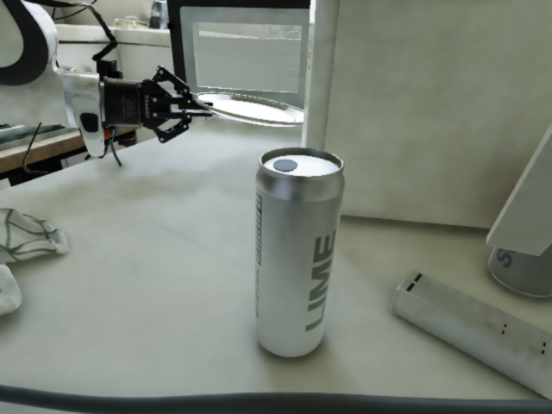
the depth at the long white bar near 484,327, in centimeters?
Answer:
26.0
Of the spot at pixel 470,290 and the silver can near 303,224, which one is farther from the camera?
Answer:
spot at pixel 470,290
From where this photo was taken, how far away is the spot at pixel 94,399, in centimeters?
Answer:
18.6
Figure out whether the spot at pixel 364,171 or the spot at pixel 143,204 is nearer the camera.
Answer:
spot at pixel 364,171
